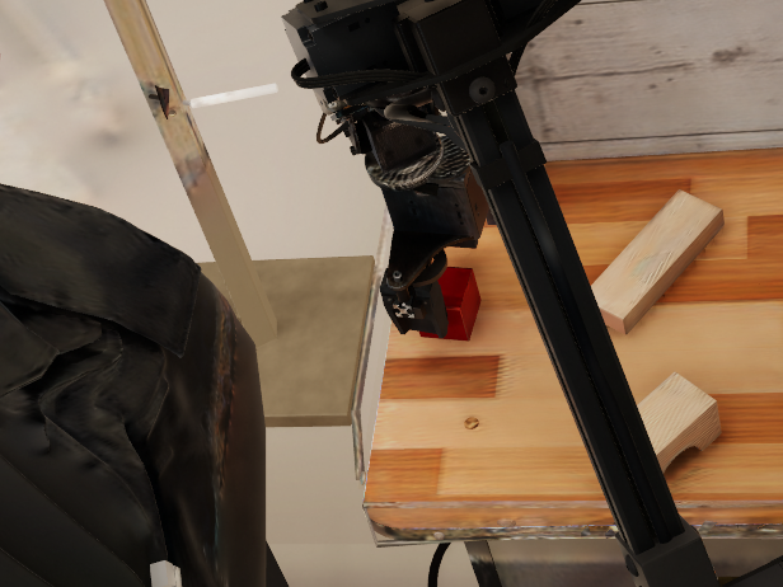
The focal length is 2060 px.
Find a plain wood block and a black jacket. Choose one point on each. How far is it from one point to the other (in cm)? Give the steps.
Plain wood block: at (622, 282), depth ≈ 110.4 cm
Black jacket: at (74, 466), depth ≈ 114.1 cm
Offset across the image ≈ 31.5 cm
Depth offset = 114.1 − 110.4 = 3.7 cm
Straight-line distance = √(offset across the image² + depth offset²) = √(31.5² + 3.7²) = 31.7 cm
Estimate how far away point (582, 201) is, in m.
1.167
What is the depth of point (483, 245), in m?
1.164
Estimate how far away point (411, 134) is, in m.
1.014
